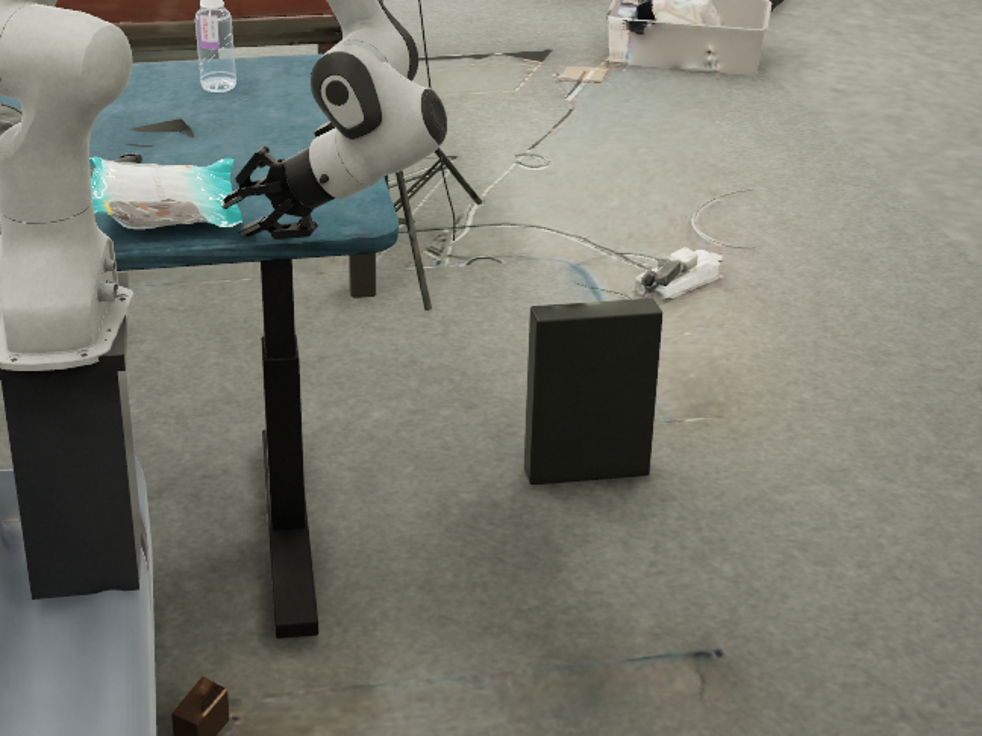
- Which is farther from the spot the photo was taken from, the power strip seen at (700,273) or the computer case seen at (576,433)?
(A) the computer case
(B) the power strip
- B
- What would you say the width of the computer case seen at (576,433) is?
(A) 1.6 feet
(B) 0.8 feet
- B
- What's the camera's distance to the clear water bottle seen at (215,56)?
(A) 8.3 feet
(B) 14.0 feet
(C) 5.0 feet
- A
